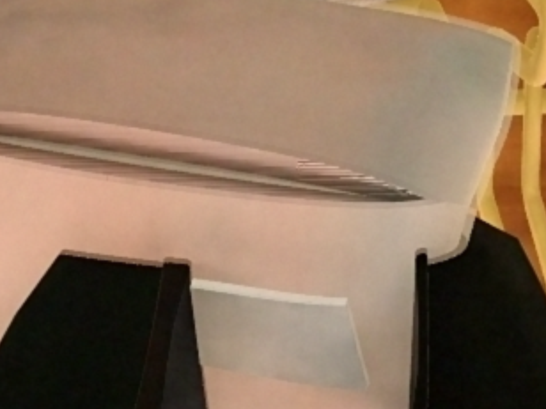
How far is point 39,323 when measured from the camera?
0.346ft

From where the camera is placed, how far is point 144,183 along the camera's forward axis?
0.362 feet

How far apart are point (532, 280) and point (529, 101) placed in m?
0.095

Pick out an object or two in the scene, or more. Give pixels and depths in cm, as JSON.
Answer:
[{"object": "beige cloth pouch", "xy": [325, 225], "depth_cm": 10.7}]

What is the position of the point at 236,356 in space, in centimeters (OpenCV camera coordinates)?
(-0.4, 1.6, 11.7)

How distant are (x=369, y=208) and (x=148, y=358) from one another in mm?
25

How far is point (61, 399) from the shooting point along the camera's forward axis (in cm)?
9.8

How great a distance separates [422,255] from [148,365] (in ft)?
0.094

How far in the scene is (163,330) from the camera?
0.103 metres

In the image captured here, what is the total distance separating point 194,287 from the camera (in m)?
0.111

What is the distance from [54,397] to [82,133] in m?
0.031

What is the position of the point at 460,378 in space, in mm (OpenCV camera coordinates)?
(16, 15, 96)

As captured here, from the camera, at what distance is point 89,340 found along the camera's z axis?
0.339 ft

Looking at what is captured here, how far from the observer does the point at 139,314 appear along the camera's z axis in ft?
0.346

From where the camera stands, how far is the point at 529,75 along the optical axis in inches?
6.54
